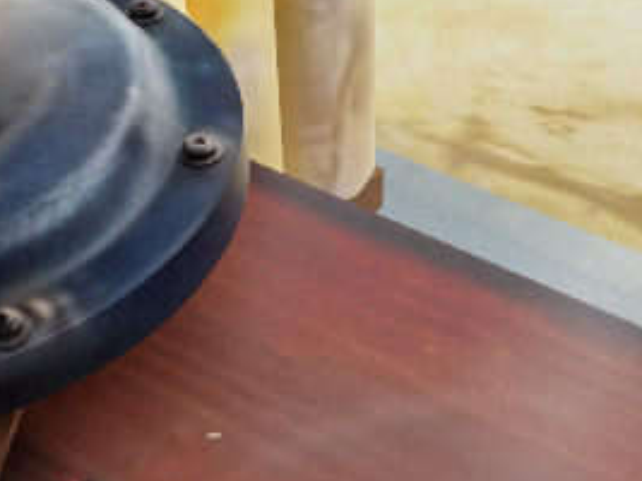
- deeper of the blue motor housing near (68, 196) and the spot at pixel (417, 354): the spot at pixel (417, 354)
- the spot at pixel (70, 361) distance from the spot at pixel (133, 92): 74 mm
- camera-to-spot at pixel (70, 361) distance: 275 mm
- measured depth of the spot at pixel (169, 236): 289 mm
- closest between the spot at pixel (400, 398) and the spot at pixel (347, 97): the spot at pixel (400, 398)
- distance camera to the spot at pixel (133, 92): 311 mm
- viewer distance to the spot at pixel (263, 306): 355 mm
